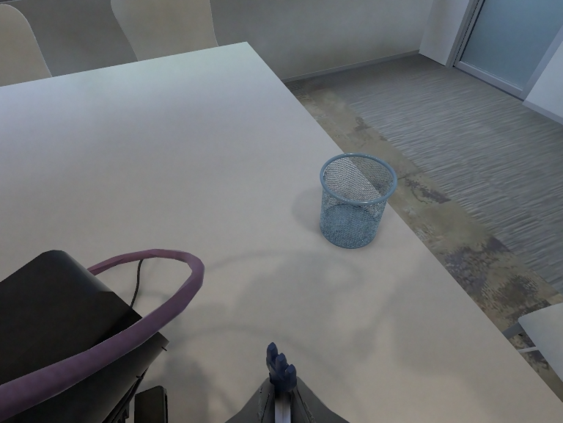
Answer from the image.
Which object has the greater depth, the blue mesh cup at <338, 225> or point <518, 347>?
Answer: Point <518, 347>.
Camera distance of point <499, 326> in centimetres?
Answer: Approximately 127.8 centimetres.
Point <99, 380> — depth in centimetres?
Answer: Approximately 10.8 centimetres.
